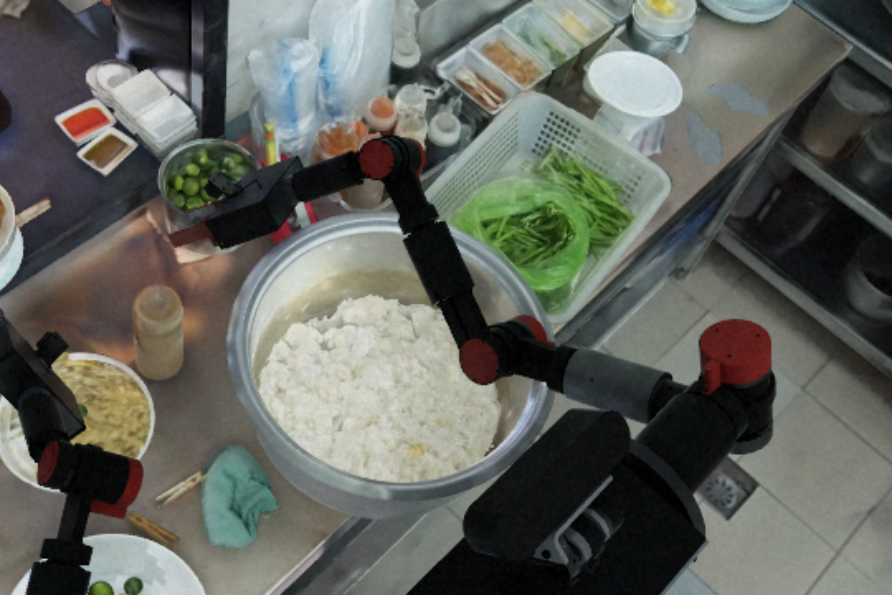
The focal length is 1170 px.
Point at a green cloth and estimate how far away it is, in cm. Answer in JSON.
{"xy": [228, 485], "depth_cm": 160.3}
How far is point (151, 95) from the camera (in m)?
1.880
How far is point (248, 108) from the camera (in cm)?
187.8
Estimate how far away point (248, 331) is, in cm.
157.7
